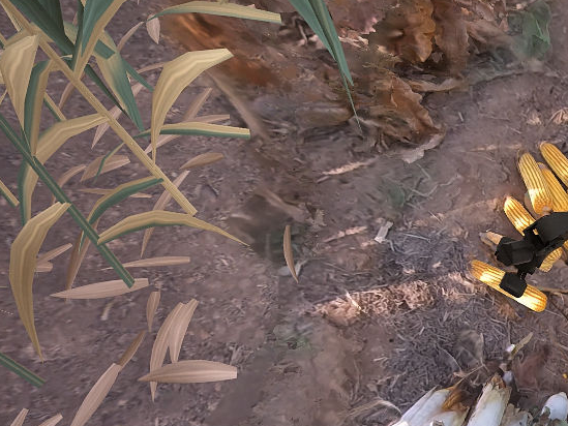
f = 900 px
**Question:** Estimate how far the bare yellow ear seen at column 528, row 169 lies from pixel column 518, row 205 in the physical scene. In centimetres, please.
**Answer:** approx. 13 centimetres

**Question:** Estimate how far pixel column 363, row 53 lies from pixel column 324, row 321 in the physical scene. In centimetres, please.
**Answer:** approx. 92 centimetres

**Question:** Estimate how far pixel column 420, row 32 lies from pixel column 309, row 378 in the physical scene. In centimetres, please.
**Answer:** approx. 105 centimetres

**Question:** Estimate how far pixel column 538, row 353 lies from pixel column 410, row 135 in the physical scene. In centimetres, please.
**Answer:** approx. 76 centimetres

